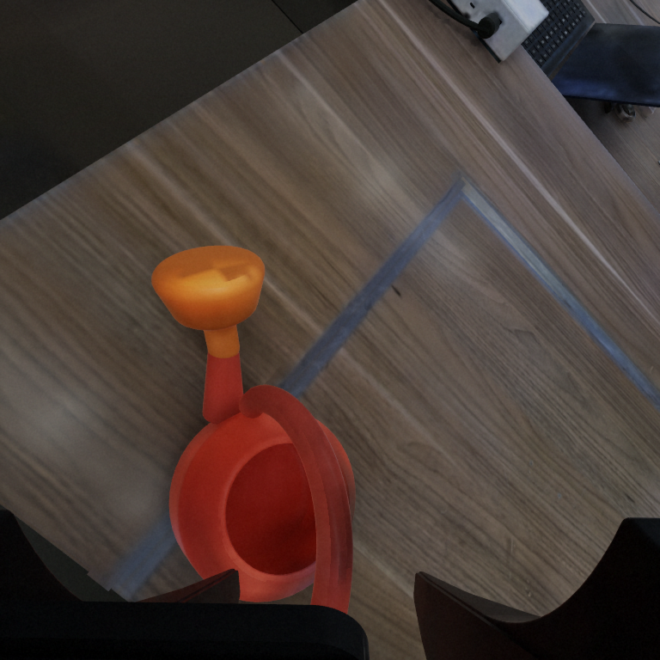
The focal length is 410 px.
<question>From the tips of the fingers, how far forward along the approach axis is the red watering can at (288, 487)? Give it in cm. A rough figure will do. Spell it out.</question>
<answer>thirteen centimetres</answer>
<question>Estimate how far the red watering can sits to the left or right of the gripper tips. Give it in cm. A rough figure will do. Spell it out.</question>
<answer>left three centimetres</answer>
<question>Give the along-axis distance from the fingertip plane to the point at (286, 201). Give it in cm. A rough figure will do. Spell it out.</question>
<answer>twenty-six centimetres</answer>
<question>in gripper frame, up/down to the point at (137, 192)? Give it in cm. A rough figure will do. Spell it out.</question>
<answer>up thirteen centimetres</answer>
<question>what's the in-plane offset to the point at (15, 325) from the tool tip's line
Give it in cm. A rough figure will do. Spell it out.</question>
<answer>left twenty centimetres; up five centimetres</answer>
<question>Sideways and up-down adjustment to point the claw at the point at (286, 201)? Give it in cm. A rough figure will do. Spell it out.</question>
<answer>left four centimetres; up twelve centimetres</answer>
